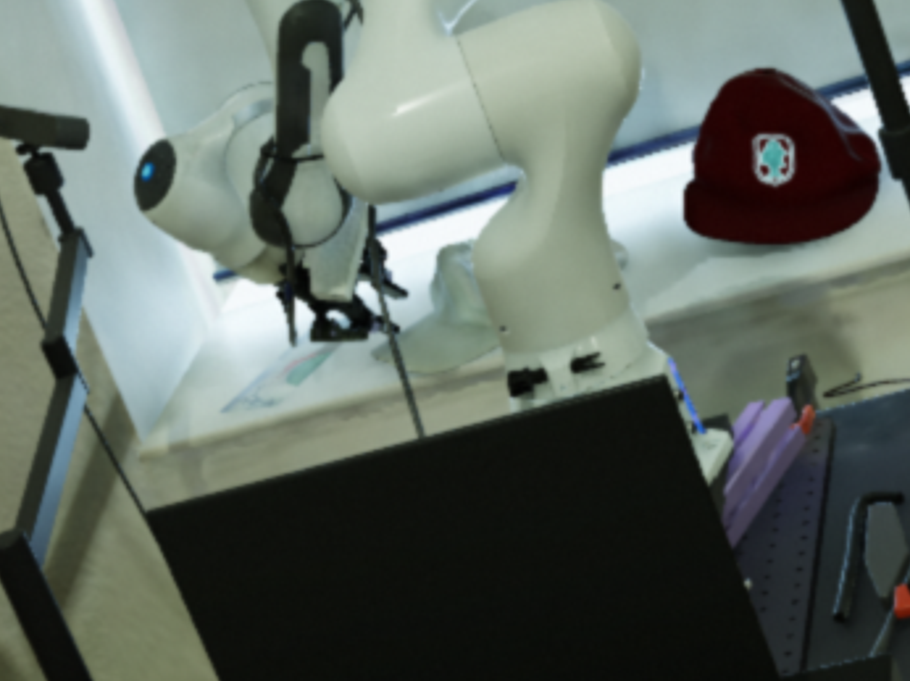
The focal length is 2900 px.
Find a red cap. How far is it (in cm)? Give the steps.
Location: (814, 187)
Endpoints: (692, 156), (881, 156)
Apparent span = 881 - 692 = 189 px
True span ≈ 18.4 cm
Depth = focal length * true span / apparent span = 2900 * 18.4 / 189 = 282.3 cm
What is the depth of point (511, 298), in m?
2.257
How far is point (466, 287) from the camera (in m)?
2.878
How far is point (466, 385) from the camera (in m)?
2.844
